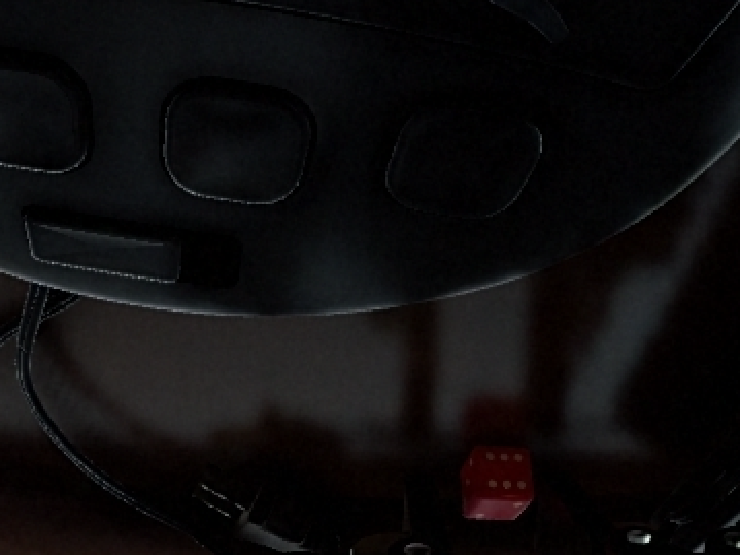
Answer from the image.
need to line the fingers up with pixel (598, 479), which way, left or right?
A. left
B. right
B. right
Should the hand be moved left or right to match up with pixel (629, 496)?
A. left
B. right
B. right
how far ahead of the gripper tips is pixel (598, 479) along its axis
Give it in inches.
0.6 inches
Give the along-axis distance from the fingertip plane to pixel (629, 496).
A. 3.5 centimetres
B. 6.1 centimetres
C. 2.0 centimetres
C. 2.0 centimetres
